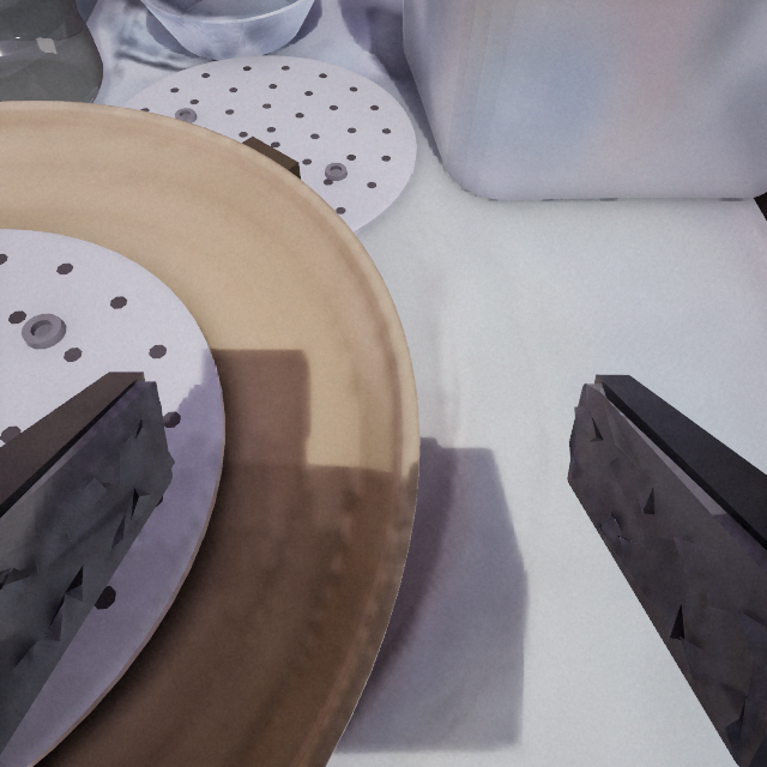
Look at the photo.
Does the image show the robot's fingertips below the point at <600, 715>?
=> no
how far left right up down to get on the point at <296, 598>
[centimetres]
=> 1.9 centimetres to the left and 6.3 centimetres down
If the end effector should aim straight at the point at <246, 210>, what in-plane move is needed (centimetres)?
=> 4.5 centimetres to the left and 1.7 centimetres up
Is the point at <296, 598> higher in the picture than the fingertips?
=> no
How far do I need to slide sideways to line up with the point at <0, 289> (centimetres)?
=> 11.5 centimetres to the left
